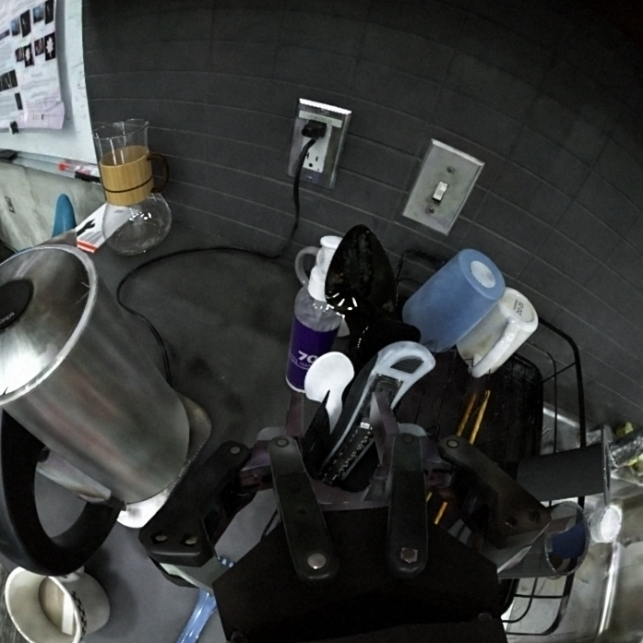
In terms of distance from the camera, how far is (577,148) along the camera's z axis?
0.237m

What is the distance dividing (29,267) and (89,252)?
418mm

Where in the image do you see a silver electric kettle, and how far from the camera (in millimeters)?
(123,420), 172 millimeters

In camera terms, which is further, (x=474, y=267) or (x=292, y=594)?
(x=474, y=267)

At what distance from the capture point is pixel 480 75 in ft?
0.764

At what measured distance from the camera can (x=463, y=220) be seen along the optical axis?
0.366 meters

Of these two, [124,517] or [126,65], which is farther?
[126,65]

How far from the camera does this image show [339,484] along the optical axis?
0.878 feet

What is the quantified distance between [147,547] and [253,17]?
465 millimetres

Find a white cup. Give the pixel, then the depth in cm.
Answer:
(91, 606), 14.8 cm

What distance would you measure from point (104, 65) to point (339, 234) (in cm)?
51.0

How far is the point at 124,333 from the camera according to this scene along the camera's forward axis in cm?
17.4

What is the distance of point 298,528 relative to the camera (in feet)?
0.256

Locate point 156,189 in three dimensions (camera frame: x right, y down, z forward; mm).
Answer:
(-264, -214, 434)

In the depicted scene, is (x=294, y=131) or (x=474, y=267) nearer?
(x=474, y=267)

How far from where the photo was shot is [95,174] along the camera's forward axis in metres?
0.643

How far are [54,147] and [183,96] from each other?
31.31 inches

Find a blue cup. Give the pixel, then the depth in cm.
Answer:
(462, 292), 32.1 cm

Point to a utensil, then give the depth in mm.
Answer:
(365,303), 251 mm

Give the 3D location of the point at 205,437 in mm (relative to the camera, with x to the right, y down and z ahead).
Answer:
(-125, 126, 312)

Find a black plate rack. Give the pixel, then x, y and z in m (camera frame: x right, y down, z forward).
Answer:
[583, 424], at (0.324, 0.125, 0.284)

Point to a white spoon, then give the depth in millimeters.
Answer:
[338, 377], 229 millimeters

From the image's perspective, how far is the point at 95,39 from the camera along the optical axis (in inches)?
11.03
